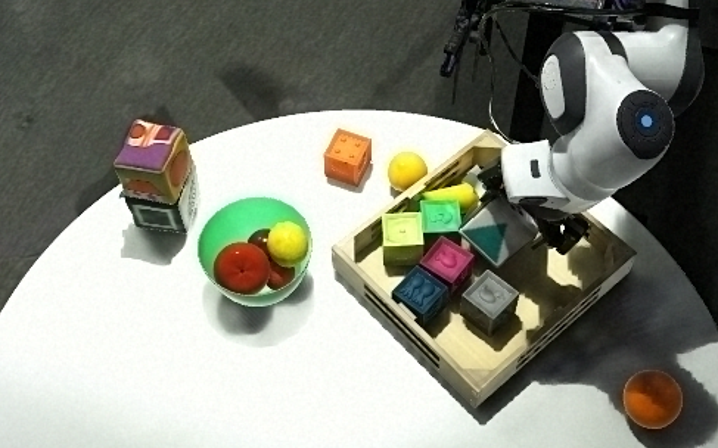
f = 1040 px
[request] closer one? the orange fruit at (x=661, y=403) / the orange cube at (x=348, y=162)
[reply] The orange fruit.
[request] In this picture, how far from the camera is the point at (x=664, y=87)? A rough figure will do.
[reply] 1.1 m.
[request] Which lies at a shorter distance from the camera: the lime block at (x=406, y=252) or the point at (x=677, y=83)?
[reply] The point at (x=677, y=83).
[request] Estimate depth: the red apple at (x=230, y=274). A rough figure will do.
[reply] 1.3 m.
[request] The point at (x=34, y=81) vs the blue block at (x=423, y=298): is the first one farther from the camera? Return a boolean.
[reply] True
